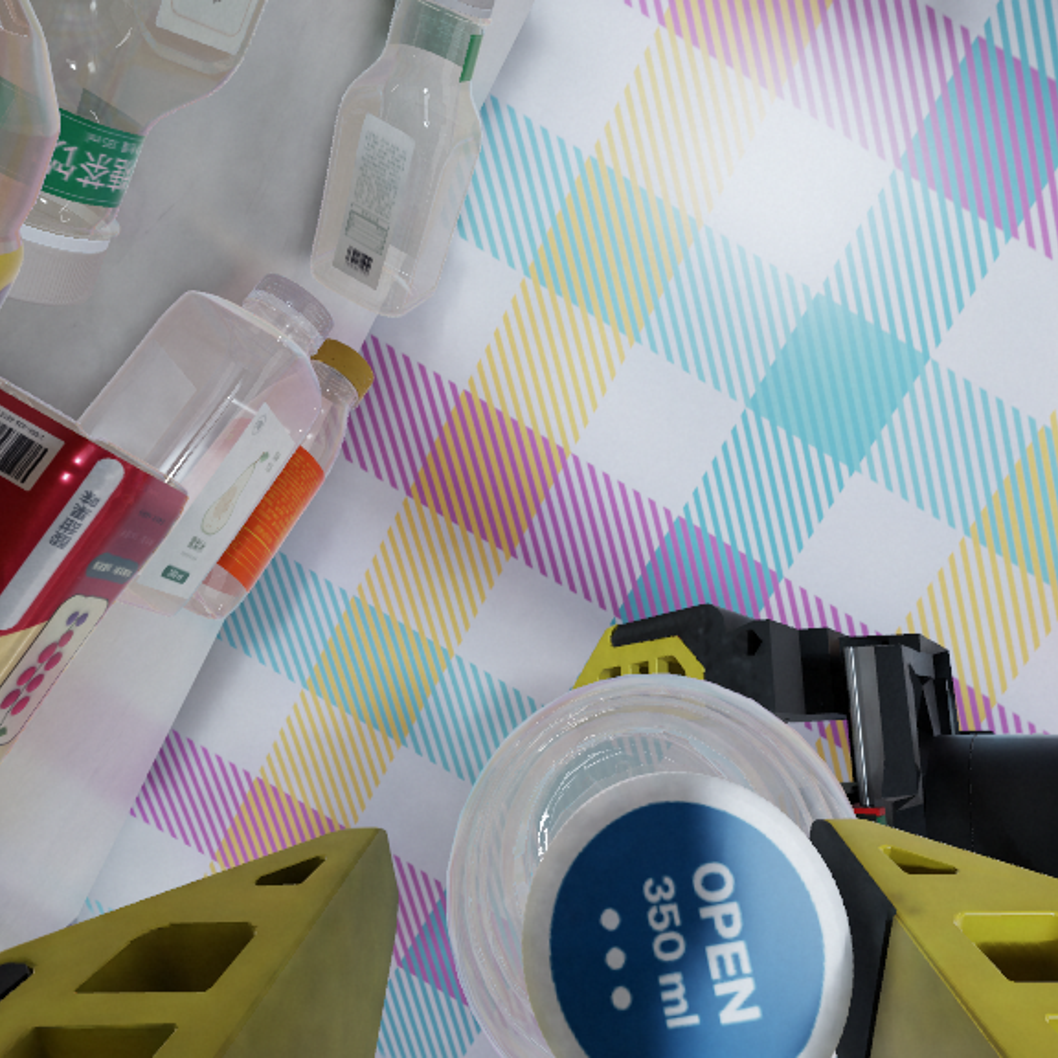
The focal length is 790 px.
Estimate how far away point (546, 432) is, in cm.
55.7
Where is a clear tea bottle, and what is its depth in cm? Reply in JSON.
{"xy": [430, 116], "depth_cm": 34.8}
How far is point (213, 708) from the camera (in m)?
0.621
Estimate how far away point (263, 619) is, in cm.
60.3
